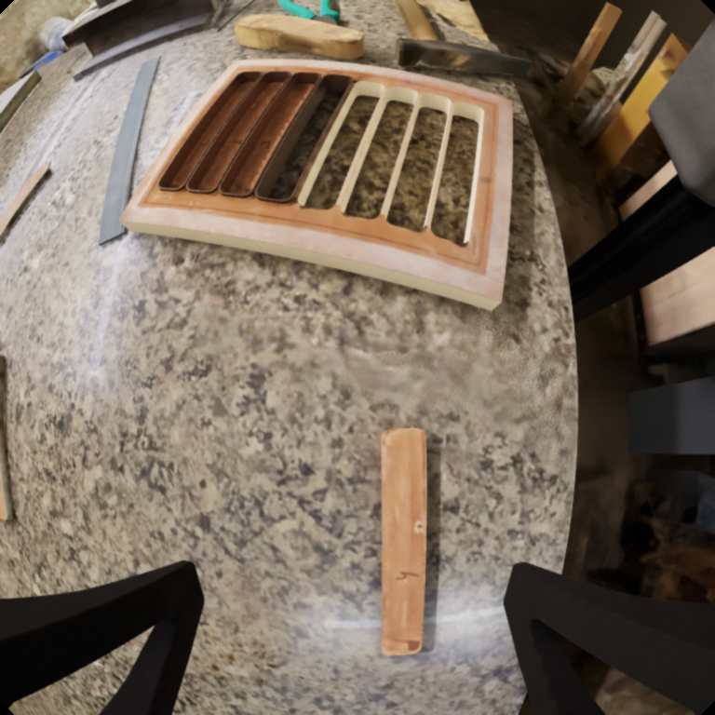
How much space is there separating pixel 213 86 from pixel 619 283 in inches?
30.33

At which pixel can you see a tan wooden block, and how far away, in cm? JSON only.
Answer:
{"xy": [247, 32], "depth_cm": 20.6}

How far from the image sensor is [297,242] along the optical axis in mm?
163

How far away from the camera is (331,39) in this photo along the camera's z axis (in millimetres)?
196

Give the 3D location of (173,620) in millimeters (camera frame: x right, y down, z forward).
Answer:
(-40, 57, 51)

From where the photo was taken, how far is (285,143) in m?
0.18

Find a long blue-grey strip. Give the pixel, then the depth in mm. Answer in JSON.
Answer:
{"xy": [131, 122], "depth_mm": 205}

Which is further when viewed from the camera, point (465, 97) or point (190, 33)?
point (190, 33)

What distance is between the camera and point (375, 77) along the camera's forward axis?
0.19 meters

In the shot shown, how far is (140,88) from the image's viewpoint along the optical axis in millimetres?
217

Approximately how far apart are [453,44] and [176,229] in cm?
27.0

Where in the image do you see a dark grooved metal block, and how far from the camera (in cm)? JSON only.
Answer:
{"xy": [157, 26], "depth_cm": 23.7}

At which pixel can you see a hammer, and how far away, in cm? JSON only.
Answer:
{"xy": [422, 46], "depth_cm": 19.3}

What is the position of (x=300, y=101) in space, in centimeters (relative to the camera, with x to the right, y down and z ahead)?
(-4.1, -18.4, 19.6)

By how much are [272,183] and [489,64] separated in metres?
0.23

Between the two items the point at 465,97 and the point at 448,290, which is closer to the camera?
the point at 448,290

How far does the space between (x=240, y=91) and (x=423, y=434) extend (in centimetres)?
27.8

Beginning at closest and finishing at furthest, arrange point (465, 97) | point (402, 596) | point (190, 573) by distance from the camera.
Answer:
1. point (190, 573)
2. point (402, 596)
3. point (465, 97)

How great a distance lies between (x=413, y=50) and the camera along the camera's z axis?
0.639 ft

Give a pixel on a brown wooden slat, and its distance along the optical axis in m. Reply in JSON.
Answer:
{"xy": [411, 489], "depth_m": 0.148}

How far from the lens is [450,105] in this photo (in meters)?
0.19

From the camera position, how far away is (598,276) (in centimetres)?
59.4
